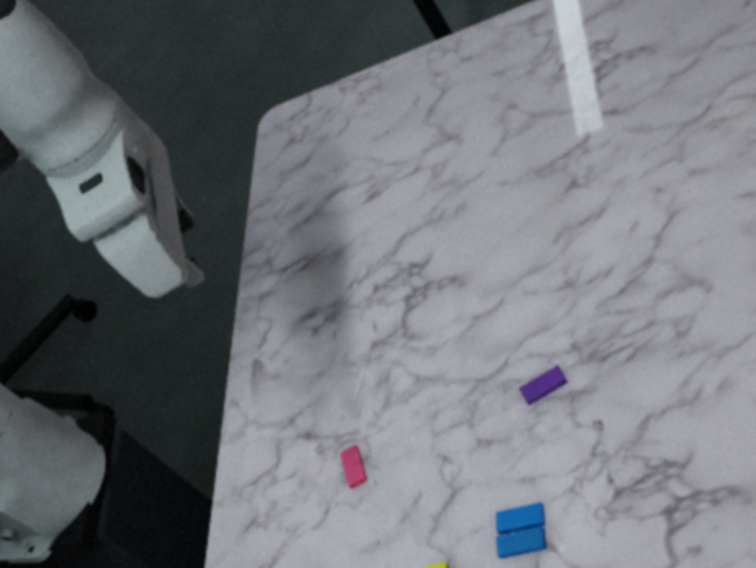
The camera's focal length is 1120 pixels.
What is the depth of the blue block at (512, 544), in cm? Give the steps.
Actual span ~ 4.4 cm
Edge pixels: (496, 548), (544, 537)
Span in the image = sqrt((544 - 496)**2 + (548 - 537)**2) = 49 px
Depth = focal length * actual span / span in the image = 1120 * 4.4 / 49 = 100.6 cm
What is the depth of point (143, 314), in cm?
269.0
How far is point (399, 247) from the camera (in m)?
1.267
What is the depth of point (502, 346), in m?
1.110
